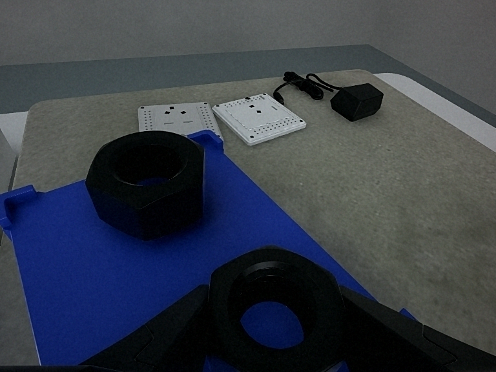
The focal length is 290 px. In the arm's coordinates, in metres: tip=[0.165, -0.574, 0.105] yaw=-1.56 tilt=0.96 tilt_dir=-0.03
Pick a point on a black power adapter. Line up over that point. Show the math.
Black power adapter: pixel (358, 97)
Going straight down, the gripper lands at: (256, 330)
Gap right in the picture ~ 0.136 m
Gap up in the picture ~ 0.286 m
Picture right, in the arm's axes = (cos(yaw), sin(yaw)) = (cos(-1.56), sin(-1.56)) = (0.011, -1.000)
Picture up, in the arm's axes = (-sin(yaw), cos(yaw)) = (1.000, 0.011)
Move = gap right * picture right + gap up * picture up = 0.136 * (0.011, -1.000) + 0.286 * (1.000, 0.011) = (0.287, -0.133) m
Goal = tip + move = (0.165, -0.574) + (0.287, -0.133) = (0.452, -0.707) m
Distance to move = sqrt(0.287**2 + (-0.133)**2) = 0.316 m
Lined up before the move (within 0.02 m)? 0.316 >= 0.02, so no
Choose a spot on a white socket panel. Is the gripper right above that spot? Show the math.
White socket panel: pixel (246, 123)
Going straight down, the gripper lands at: (256, 330)
Gap right in the picture ~ 0.001 m
Gap up in the picture ~ 0.245 m
Picture right, in the arm's axes = (cos(yaw), sin(yaw)) = (cos(-1.56), sin(-1.56)) = (0.011, -1.000)
Picture up, in the arm's axes = (-sin(yaw), cos(yaw)) = (1.000, 0.011)
Move = gap right * picture right + gap up * picture up = 0.001 * (0.011, -1.000) + 0.245 * (1.000, 0.011) = (0.245, 0.002) m
Goal = tip + move = (0.165, -0.574) + (0.245, 0.002) = (0.410, -0.572) m
Distance to move = sqrt(0.245**2 + 0.002**2) = 0.245 m
Lined up (within 0.02 m)? 0.245 >= 0.02, so no
